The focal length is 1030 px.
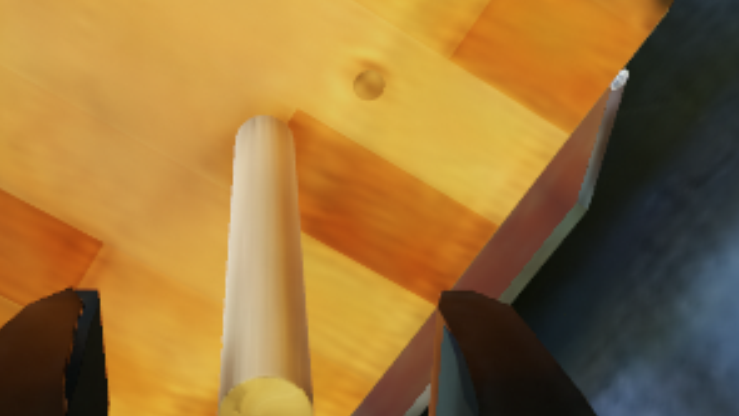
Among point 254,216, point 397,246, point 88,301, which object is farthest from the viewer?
point 397,246

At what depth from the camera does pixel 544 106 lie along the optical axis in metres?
0.266

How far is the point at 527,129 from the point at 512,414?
146mm

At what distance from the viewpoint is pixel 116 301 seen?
11.01 inches

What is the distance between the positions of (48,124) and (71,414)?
13.9 centimetres

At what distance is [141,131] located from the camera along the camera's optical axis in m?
0.260

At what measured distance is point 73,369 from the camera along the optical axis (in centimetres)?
13.9

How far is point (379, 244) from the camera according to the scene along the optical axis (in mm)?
279

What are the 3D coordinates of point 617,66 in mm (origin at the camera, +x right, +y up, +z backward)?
(62, 35, -263)

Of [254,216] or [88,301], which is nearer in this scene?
[88,301]

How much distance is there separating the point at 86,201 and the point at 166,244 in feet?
0.079

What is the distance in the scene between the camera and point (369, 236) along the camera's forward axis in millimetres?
278

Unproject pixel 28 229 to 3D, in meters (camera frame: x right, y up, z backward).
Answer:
(-0.091, -0.006, -0.268)

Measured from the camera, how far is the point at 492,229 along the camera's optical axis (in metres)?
0.280

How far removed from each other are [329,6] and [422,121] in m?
0.038

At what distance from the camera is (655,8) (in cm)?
25.8

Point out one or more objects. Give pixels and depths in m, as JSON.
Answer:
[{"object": "wooden stick", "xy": [269, 349], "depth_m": 0.161}]

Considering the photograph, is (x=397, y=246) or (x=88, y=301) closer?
(x=88, y=301)
